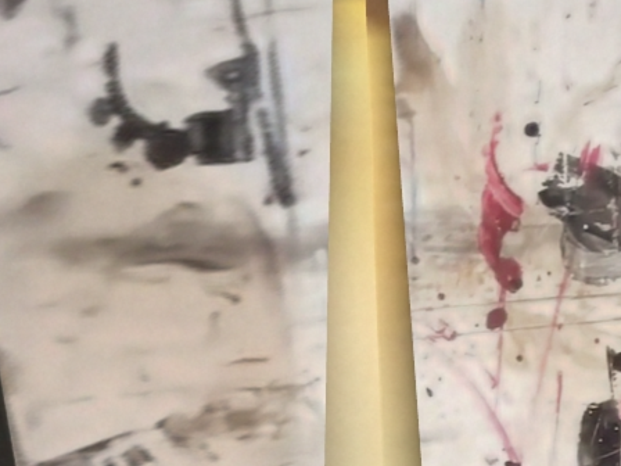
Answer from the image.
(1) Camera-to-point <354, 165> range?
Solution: 134mm
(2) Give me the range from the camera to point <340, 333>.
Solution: 110mm
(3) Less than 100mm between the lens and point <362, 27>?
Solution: No
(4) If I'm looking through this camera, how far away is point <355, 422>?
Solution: 100mm
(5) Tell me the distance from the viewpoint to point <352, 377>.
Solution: 104mm
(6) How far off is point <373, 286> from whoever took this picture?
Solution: 115mm
